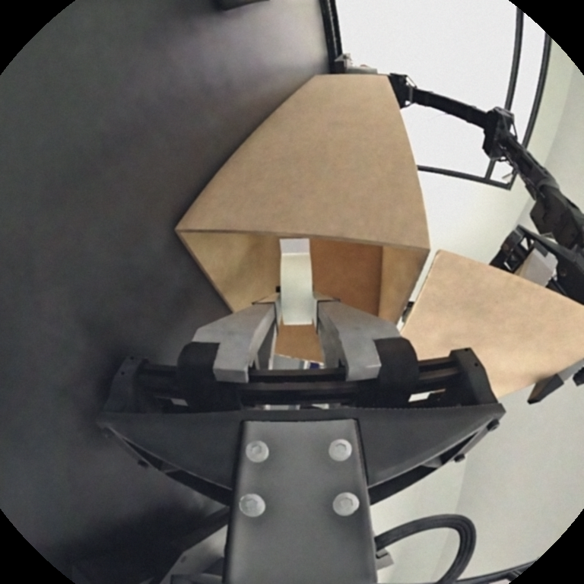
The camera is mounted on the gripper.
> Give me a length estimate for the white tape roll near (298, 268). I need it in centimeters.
~5.6 cm
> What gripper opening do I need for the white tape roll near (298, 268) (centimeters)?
~1.9 cm
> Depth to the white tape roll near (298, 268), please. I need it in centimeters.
~15.4 cm
